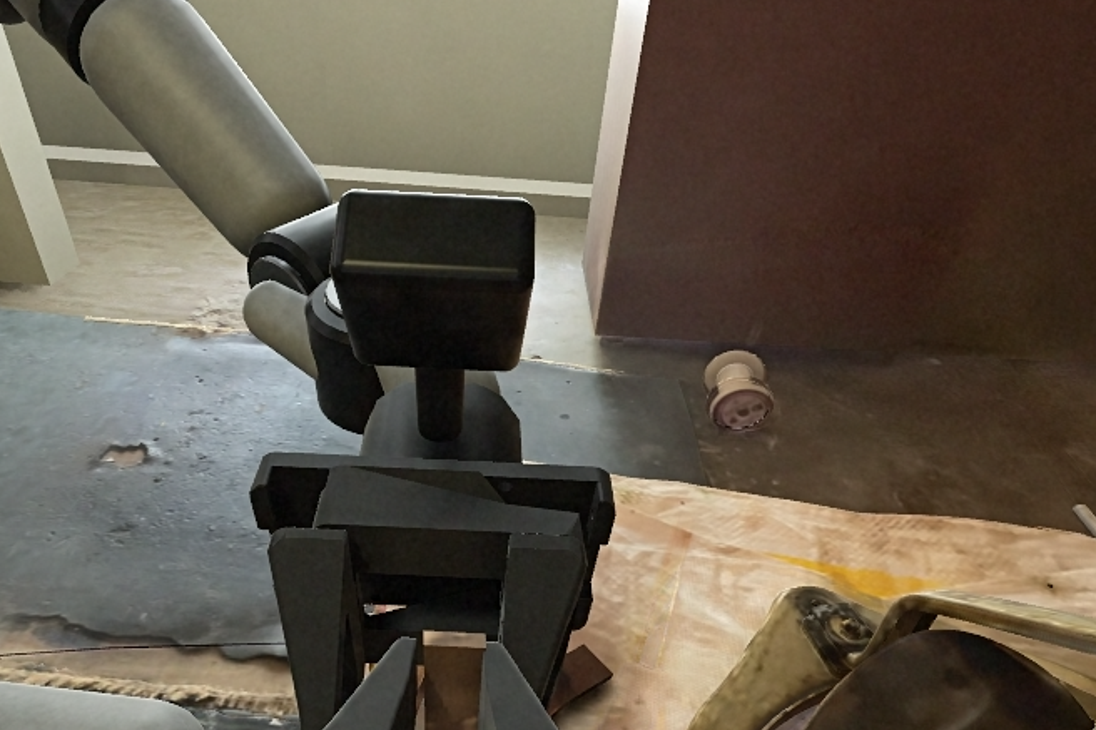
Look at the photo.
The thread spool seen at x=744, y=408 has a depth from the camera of 98.5 cm.
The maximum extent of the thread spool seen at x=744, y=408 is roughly 11.5 cm.
